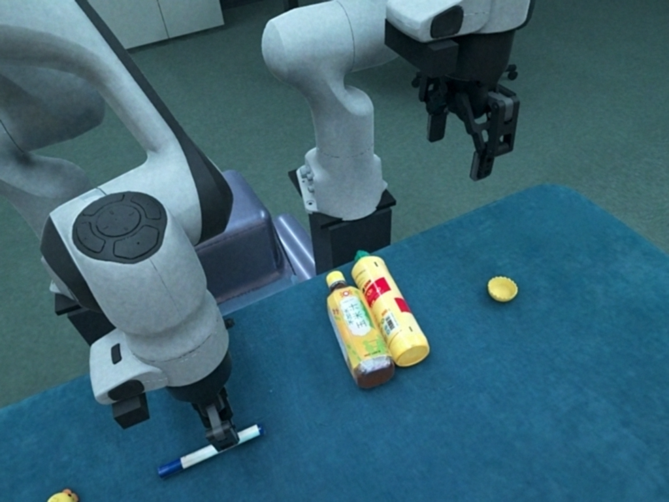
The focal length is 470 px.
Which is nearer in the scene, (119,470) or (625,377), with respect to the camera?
(119,470)

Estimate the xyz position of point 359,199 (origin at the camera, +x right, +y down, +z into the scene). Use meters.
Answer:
(0.050, -0.102, 0.925)

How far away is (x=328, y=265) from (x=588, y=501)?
2.094 feet

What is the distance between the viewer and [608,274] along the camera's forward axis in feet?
2.671

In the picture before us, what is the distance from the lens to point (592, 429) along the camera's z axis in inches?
24.74

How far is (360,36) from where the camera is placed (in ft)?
2.348

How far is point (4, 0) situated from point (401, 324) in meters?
0.574

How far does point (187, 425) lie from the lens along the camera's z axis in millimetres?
665

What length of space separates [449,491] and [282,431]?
0.759ft

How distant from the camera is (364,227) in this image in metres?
0.971

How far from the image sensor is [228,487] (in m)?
0.603

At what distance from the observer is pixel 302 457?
2.049 feet

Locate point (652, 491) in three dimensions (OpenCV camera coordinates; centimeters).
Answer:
(38.9, 29.5, 57.1)

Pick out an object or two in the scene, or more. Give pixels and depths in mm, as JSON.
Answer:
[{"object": "corn tea bottle", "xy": [355, 308], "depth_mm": 721}, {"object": "small yellow scalloped cup", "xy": [502, 287], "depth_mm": 800}]

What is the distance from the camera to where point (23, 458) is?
2.116ft

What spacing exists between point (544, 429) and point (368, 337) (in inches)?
10.46

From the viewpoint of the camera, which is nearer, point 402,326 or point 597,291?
point 402,326

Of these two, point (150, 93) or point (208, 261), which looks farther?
point (208, 261)
